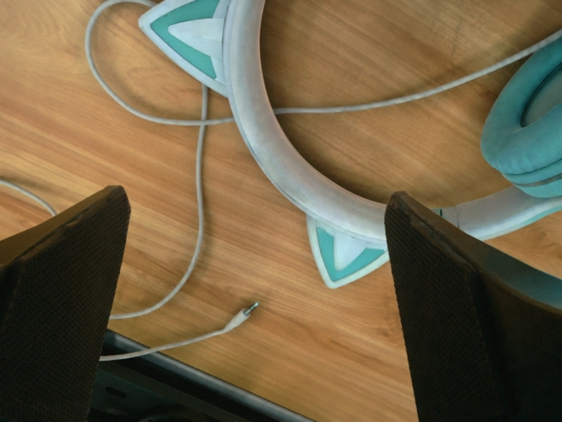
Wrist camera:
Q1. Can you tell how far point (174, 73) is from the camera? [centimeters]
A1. 26.8 centimeters

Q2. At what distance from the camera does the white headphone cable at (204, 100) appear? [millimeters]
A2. 270 millimeters

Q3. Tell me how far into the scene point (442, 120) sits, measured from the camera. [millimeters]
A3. 268 millimeters

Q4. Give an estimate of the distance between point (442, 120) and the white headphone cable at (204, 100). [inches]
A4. 4.9 inches

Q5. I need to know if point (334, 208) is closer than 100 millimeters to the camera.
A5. No

